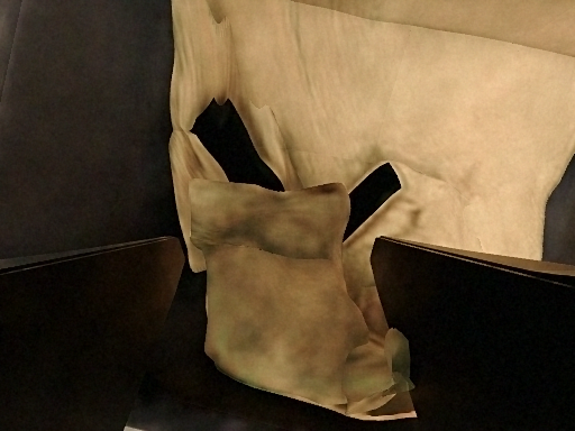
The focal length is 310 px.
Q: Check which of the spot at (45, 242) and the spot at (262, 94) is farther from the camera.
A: spot at (262, 94)
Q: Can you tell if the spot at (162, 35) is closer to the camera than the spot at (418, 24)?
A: no
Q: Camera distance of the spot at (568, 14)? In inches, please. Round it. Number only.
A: 4
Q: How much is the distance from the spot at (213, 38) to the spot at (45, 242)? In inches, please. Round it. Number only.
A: 4
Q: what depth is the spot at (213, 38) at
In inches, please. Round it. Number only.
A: 5
